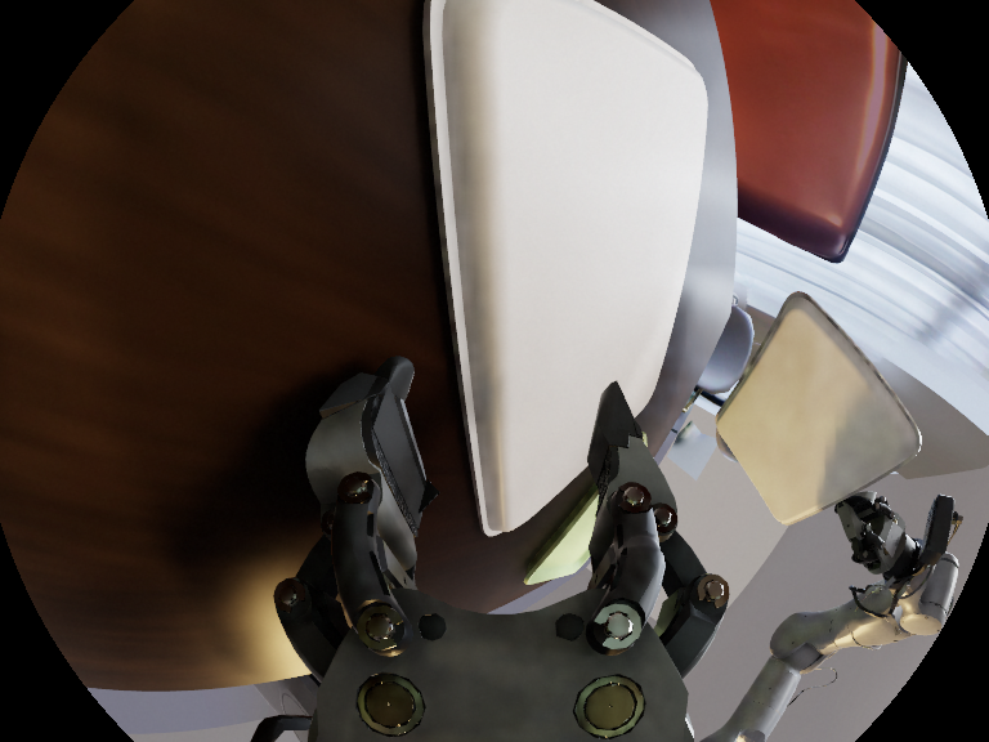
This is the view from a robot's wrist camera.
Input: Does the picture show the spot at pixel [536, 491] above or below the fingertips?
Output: below
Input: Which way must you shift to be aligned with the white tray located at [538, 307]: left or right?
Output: right
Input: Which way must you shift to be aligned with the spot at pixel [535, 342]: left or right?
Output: right
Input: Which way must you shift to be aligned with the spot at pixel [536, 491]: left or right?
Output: right
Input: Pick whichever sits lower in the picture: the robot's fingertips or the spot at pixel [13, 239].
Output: the robot's fingertips
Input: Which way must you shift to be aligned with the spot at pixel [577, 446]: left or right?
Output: right
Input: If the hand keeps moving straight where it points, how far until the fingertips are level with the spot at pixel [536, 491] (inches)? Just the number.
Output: 1.0
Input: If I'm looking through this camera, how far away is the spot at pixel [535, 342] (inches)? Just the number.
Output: 5.4
